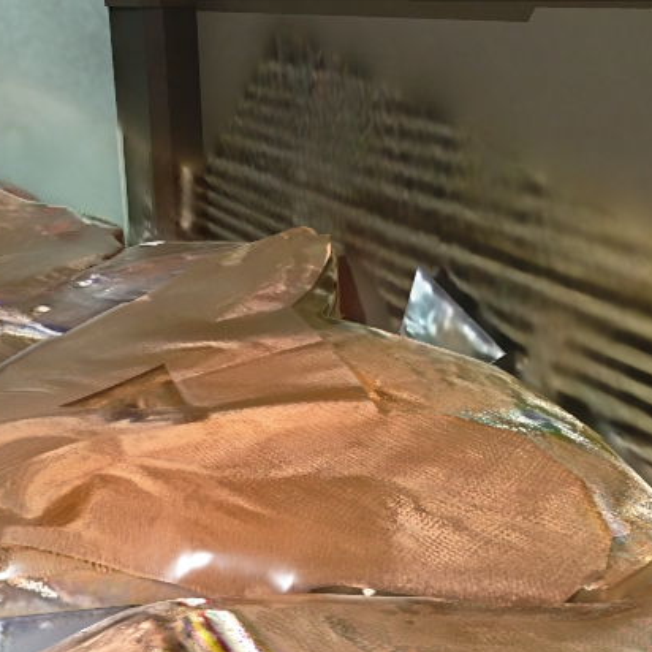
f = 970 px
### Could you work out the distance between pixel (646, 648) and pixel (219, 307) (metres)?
0.347

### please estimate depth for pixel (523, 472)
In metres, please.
0.458

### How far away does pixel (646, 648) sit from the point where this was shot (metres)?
0.371

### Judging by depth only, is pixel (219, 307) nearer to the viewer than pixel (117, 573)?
no

